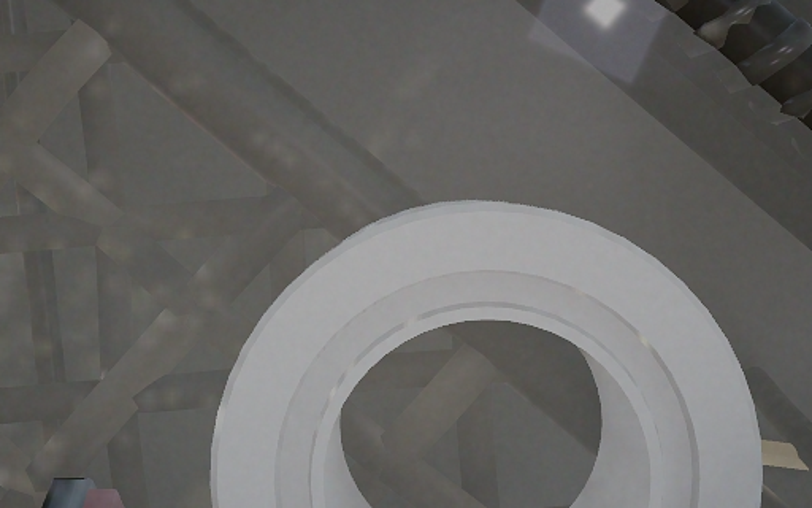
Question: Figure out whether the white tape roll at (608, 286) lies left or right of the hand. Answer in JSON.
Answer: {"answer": "right"}

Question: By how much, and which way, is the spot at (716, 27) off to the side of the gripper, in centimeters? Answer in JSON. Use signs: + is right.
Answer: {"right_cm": 3.8}

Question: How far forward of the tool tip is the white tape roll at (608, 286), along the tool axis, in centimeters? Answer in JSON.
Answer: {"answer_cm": 0.8}

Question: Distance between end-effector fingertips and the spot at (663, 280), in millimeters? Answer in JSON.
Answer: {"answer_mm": 32}

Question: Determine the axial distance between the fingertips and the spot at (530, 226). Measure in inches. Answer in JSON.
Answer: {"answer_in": 0.5}

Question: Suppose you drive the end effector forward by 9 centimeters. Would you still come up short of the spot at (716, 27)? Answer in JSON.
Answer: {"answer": false}

